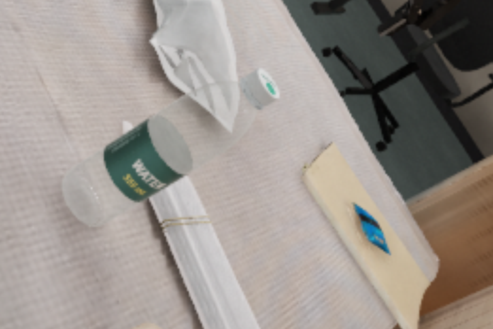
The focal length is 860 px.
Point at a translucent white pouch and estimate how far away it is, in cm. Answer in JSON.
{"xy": [195, 42], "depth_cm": 109.7}
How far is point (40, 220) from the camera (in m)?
0.757
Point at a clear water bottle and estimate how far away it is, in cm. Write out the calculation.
Position in the image: (214, 112)
Endpoints: (142, 121), (180, 179)
Size in the image = √((180 − 142)² + (179 − 121)²) = 69 px
Physical size ≈ 6.1 cm
Distance = focal length × physical size ÷ size in the image = 860 × 6.1 ÷ 69 = 76.0 cm
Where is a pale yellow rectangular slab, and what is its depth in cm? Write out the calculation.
Position in the image: (395, 275)
Endpoints: (315, 157), (419, 310)
Size in the image = √((419 − 315)² + (310 − 157)²) = 185 px
Physical size ≈ 28.8 cm
Distance = focal length × physical size ÷ size in the image = 860 × 28.8 ÷ 185 = 133.9 cm
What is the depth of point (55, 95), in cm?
89.2
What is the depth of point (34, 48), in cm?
91.2
